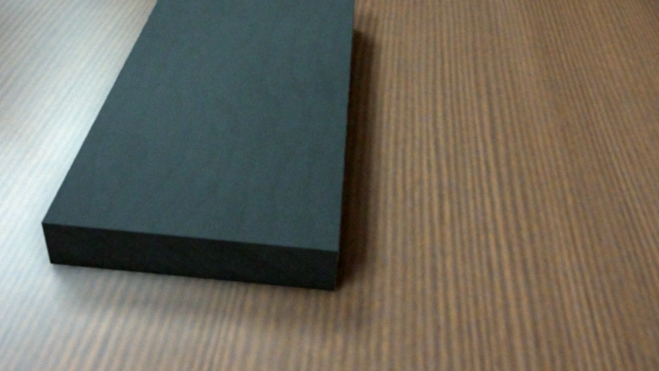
Question: Given 30cm, is the point at (x=597, y=348) nearer the camera than that?
A) No
B) Yes
Answer: B

Question: What is the Euclidean distance between the point at (x=641, y=166) and the black slab at pixel (x=177, y=148)?
A) 12.2cm
B) 25.7cm
Answer: A

Question: Judging from the image, how far is the point at (x=67, y=155) from the point at (x=267, y=67)?
A) 5.6cm
B) 1.2cm
C) 2.6cm
D) 12.3cm
Answer: A

Question: What distance is the black slab at pixel (x=177, y=148) from the camera at?
A) 29.2cm
B) 17.2cm
C) 49.6cm
Answer: B

